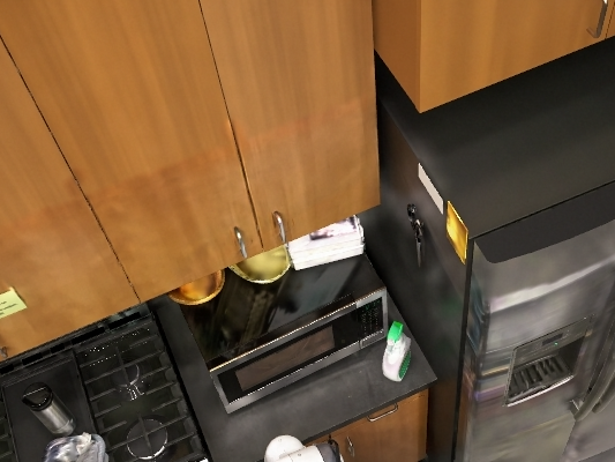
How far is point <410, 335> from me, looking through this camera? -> 2.61 m.
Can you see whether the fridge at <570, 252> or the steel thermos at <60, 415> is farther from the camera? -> The steel thermos.
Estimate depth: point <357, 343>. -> 2.53 m.
